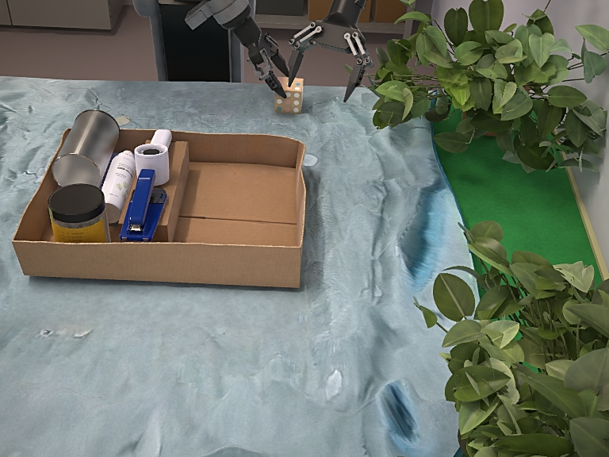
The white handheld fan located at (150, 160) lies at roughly 1.24 meters from the camera.
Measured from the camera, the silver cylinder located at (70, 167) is 1.33 meters away.
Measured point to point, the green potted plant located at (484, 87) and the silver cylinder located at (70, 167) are 0.75 meters apart.
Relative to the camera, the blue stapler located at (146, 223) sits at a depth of 1.15 meters.
